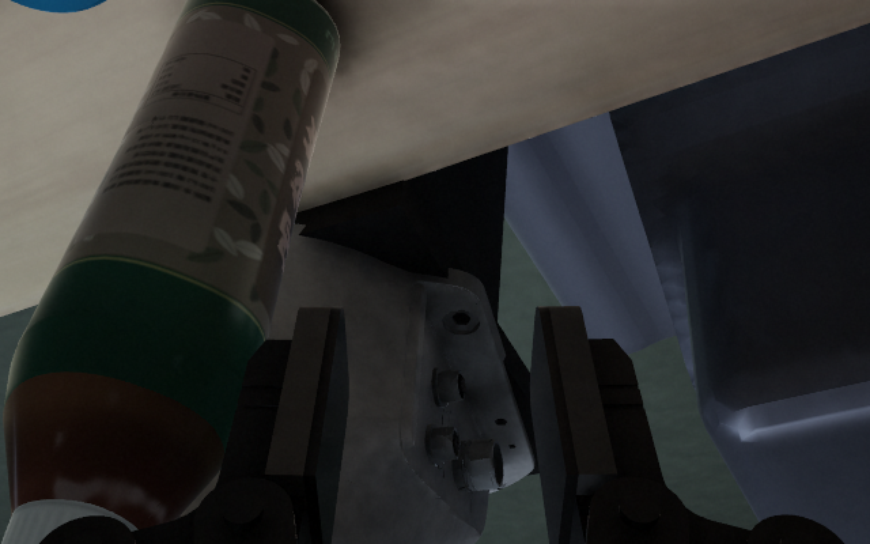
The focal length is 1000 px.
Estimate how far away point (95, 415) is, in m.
0.223
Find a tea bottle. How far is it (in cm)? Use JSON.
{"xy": [254, 101], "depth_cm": 29.9}
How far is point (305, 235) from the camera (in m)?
0.419
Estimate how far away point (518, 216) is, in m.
0.888
